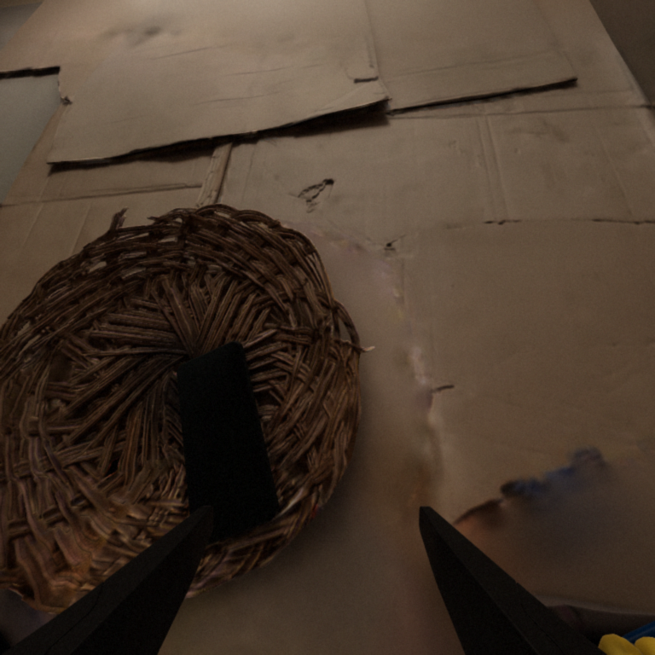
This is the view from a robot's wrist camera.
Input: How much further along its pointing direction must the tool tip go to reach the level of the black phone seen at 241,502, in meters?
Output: Roughly 0.098 m.
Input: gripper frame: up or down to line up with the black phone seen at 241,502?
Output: In the tool frame, pointing straight at the black phone seen at 241,502 requires the gripper to move down.
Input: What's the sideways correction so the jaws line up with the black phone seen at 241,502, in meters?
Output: 0.069 m left to line up with the black phone seen at 241,502.
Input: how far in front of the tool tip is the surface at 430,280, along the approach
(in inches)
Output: Still 7.7 in.
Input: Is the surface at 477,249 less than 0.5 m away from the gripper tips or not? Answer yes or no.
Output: yes
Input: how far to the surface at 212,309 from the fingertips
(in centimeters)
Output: 24.9 cm.
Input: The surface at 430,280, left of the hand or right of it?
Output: Right for the surface at 430,280.
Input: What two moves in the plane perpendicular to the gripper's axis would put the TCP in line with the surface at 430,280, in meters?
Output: The sideways and vertical offset from the gripper's axis to the surface at 430,280 is 0.134 m right and 0.131 m up.
